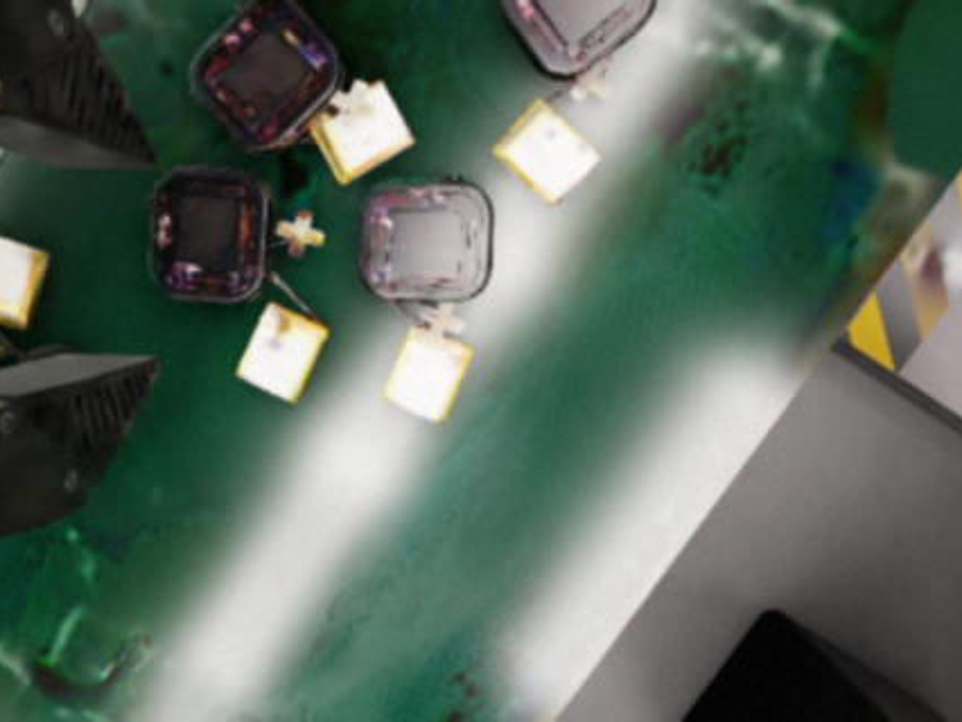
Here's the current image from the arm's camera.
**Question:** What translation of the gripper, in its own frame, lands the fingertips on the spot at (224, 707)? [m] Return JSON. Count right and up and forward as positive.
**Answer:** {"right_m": 0.009, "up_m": -0.169, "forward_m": 0.055}

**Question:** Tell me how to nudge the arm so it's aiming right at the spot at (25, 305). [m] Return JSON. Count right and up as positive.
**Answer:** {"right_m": -0.056, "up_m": -0.014}

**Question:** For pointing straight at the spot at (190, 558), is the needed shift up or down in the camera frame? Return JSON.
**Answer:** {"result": "down"}

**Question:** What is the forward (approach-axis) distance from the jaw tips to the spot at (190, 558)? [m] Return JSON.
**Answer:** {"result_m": 0.055}

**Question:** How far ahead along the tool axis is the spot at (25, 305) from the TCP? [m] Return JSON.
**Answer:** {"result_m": 0.050}

